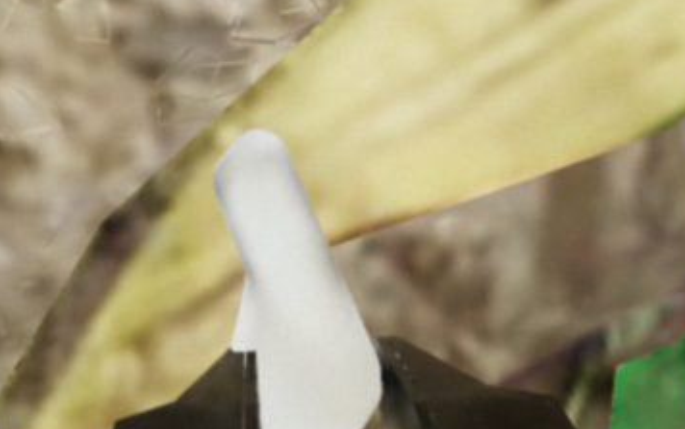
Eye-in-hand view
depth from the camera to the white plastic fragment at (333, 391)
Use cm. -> approximately 12.9 cm
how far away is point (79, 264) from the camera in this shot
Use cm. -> approximately 19.0 cm
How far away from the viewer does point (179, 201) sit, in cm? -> approximately 19.0 cm
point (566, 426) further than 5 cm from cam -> yes
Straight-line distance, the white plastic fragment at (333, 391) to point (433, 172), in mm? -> approximately 71 mm
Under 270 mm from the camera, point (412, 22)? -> yes
